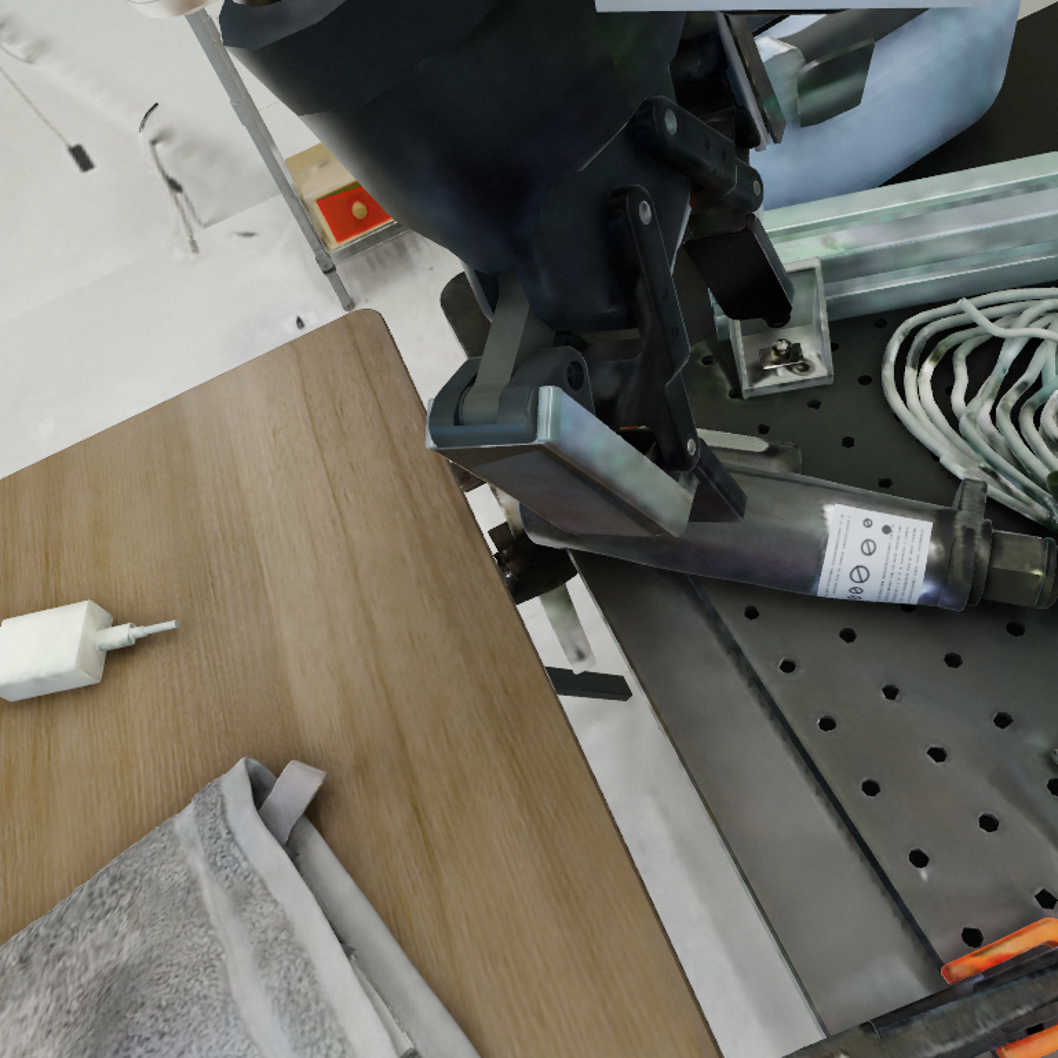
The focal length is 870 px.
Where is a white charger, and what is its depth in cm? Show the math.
Pixel: (48, 649)
Edge pixels: (77, 603), (94, 683)
Size in the image = √((94 - 77)² + (683 - 603)²) = 82 px
True size ≈ 4.0 cm
Distance from the camera = focal length · true size / size in the image = 870 · 4.0 / 82 = 42.4 cm
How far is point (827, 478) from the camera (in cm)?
36.1
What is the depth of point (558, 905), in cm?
31.0
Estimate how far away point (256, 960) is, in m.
0.30
